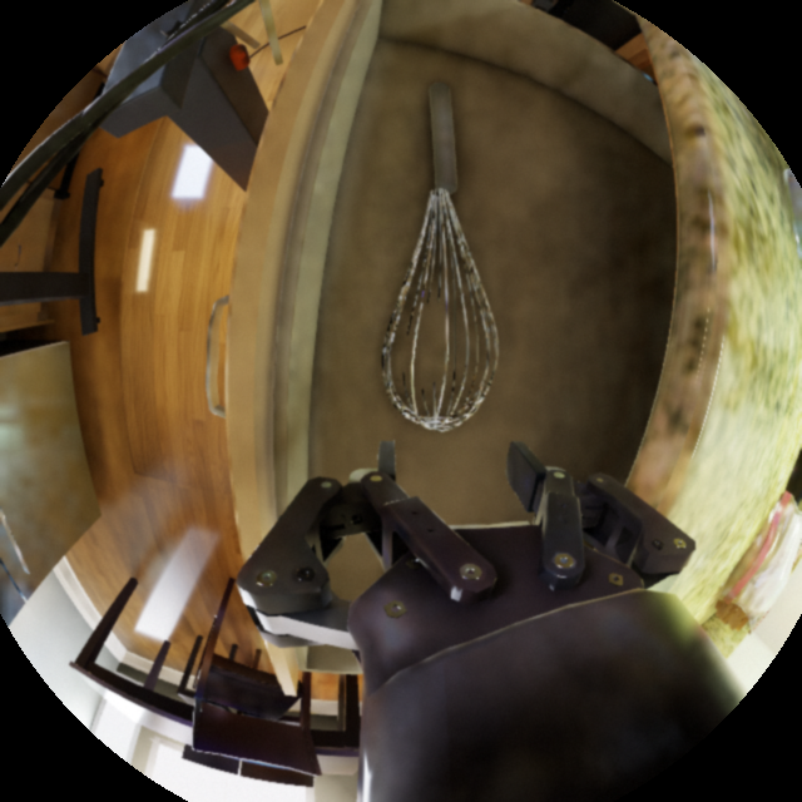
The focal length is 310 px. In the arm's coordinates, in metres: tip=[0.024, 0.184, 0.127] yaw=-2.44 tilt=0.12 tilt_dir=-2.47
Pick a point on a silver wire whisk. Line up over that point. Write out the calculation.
Silver wire whisk: pixel (444, 169)
Spot straight below the gripper: (418, 403)
Offset right in the image ≈ 0.009 m
Offset up in the image ≈ 0.184 m
Image right, in the arm's axes = (cos(yaw), sin(yaw)) = (cos(-2.44), sin(-2.44)) = (-0.764, -0.645)
Image up, in the arm's axes = (-sin(yaw), cos(yaw)) = (0.645, -0.764)
Move = offset right × image right + offset up × image up = 0.009 × (-0.764, -0.645) + 0.184 × (0.645, -0.764) = (0.112, -0.146) m
Target = tip + move = (0.024, 0.184) + (0.112, -0.146) = (0.136, 0.038) m
Distance to move = √(0.112² + (-0.146)²) = 0.184 m
Lined up before moving (within 0.02 m)? 0.184 ≥ 0.02, so no
